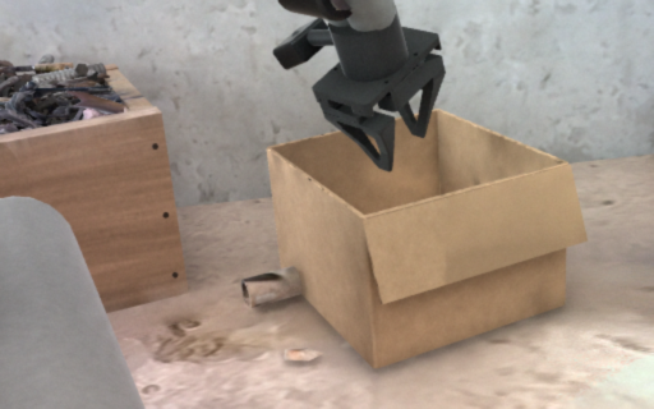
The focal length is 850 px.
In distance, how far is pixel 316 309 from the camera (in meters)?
0.81

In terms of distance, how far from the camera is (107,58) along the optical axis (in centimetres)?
99.8

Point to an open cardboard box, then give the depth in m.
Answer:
[450,266], 0.676 m

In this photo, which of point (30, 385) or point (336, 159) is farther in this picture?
point (336, 159)

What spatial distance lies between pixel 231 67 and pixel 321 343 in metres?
0.40

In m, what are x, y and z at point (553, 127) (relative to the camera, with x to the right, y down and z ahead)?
(0.288, -0.098, 1.079)

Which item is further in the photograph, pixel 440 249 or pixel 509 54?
pixel 509 54

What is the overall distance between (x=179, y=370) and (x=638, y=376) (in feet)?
1.25

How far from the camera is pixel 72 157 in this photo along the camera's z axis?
2.511 feet

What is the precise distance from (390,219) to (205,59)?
1.443 feet

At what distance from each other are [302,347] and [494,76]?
467 mm

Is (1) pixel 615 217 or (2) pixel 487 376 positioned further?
(1) pixel 615 217

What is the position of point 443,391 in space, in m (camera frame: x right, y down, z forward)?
(0.092, 0.147, 0.669)

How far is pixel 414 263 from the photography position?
0.66 metres

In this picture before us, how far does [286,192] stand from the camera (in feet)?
2.63

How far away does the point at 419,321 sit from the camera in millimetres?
706

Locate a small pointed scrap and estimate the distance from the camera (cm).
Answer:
[304, 355], 72.4 cm

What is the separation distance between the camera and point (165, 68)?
100.8 cm

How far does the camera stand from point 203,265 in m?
0.92
